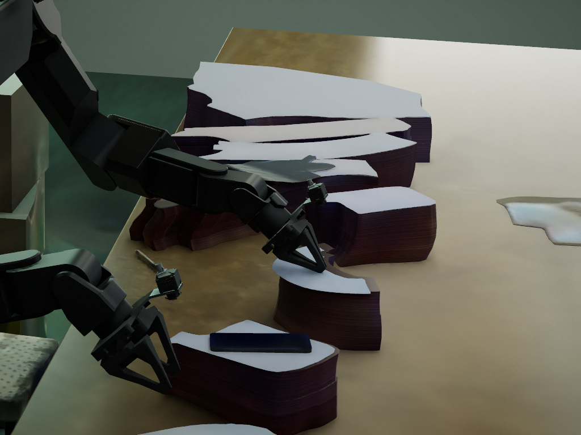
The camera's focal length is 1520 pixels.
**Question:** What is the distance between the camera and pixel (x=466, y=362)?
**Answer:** 2.48 m

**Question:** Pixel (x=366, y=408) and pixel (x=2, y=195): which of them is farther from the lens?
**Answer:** pixel (x=2, y=195)

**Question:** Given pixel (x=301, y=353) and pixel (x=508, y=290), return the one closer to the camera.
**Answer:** pixel (x=301, y=353)

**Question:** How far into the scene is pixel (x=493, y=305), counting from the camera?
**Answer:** 2.74 m

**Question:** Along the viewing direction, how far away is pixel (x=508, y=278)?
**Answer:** 2.87 m

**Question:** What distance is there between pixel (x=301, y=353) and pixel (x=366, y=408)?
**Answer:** 0.16 m

